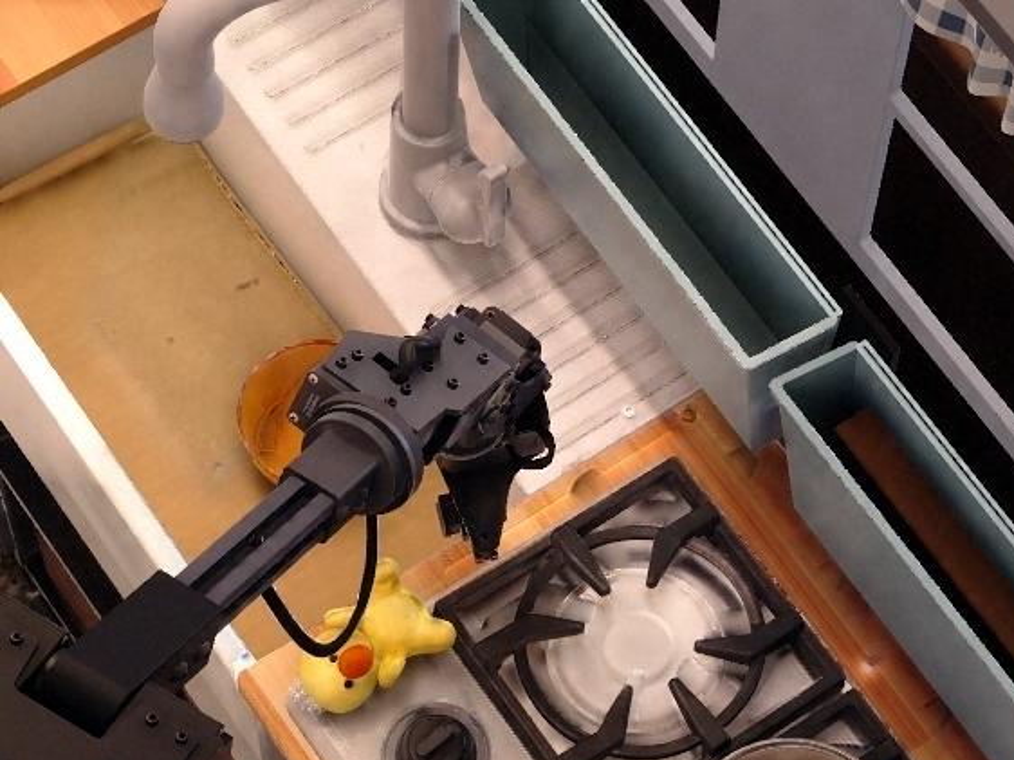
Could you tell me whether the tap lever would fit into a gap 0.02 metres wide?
No.
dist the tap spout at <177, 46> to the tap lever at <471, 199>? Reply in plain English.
Around 0.20 metres.
